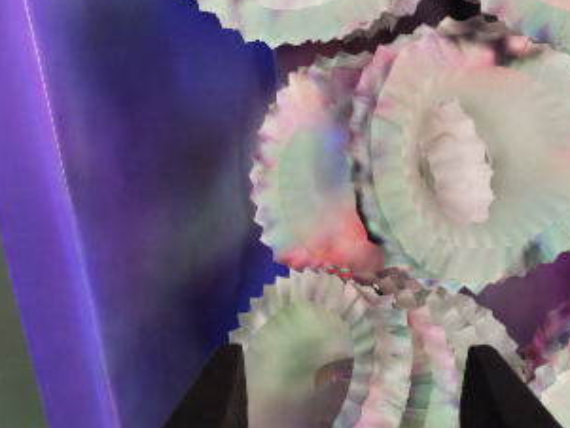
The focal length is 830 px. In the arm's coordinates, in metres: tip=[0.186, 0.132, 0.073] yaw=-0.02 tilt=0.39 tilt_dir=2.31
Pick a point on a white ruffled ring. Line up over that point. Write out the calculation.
White ruffled ring: at (315, 330)
Spot straight below the gripper: (455, 162)
Error right in the picture: about -0.031 m
Error up in the picture: about -0.045 m
Picture right, in the arm's axes = (cos(yaw), sin(yaw)) = (cos(-0.02), sin(-0.02)) = (1.000, -0.020)
Picture up, in the arm's axes = (-sin(yaw), cos(yaw)) = (0.020, 1.000)
Move = error right * picture right + error up * picture up = -0.031 * (1.000, -0.020) + (-0.045) * (0.020, 1.000) = (-0.032, -0.044) m
New position = tip + move = (0.186, 0.132) + (-0.032, -0.044) = (0.154, 0.088) m
Distance to move = sqrt((-0.032)^2 + (-0.044)^2) = 0.054 m
Lined up before the move (within 0.02 m)? 0.054 >= 0.02, so no
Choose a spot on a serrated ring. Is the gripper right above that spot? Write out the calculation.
Serrated ring: at (523, 99)
Spot straight below the gripper: (455, 162)
Error right in the picture: about 0.015 m
Error up in the picture: about 0.014 m
Picture right, in the arm's axes = (cos(yaw), sin(yaw)) = (cos(-0.02), sin(-0.02)) = (1.000, -0.020)
Picture up, in the arm's axes = (-sin(yaw), cos(yaw)) = (0.020, 1.000)
Move = error right * picture right + error up * picture up = 0.015 * (1.000, -0.020) + 0.014 * (0.020, 1.000) = (0.015, 0.014) m
New position = tip + move = (0.186, 0.132) + (0.015, 0.014) = (0.201, 0.146) m
Distance to move = sqrt(0.015^2 + 0.014^2) = 0.021 m
Lined up (within 0.02 m)? 0.021 >= 0.02, so no
